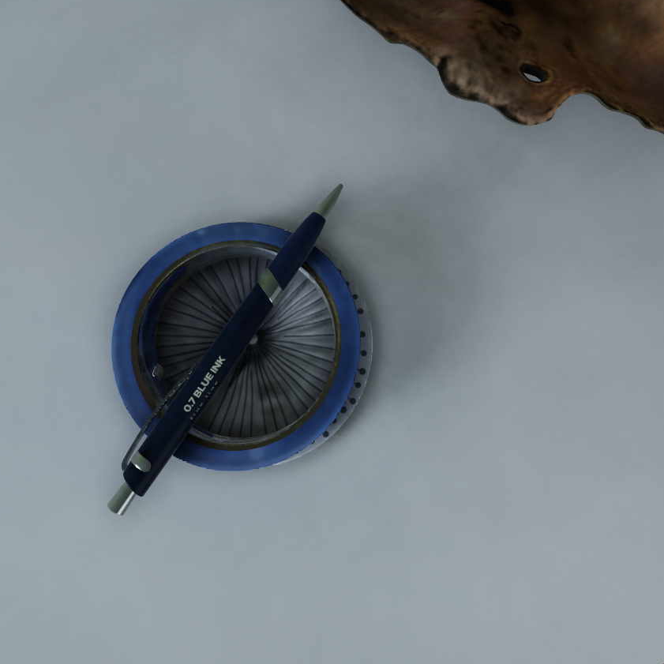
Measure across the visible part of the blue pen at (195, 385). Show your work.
Actual size ~ 13.9 cm
Endpoints: (109, 510), (327, 195)
Apparent size = sqrt((327 - 109)**2 + (510 - 195)**2) = 383 px
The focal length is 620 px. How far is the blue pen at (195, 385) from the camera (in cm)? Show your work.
Depth = focal length * actual size / apparent size = 620 * 13.9 / 383 = 22.5 cm
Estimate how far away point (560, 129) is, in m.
0.297
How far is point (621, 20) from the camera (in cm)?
28.1
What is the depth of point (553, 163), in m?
0.294
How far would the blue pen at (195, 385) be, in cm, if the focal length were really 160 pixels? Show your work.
Depth = focal length * actual size / apparent size = 160 * 13.9 / 383 = 5.8 cm
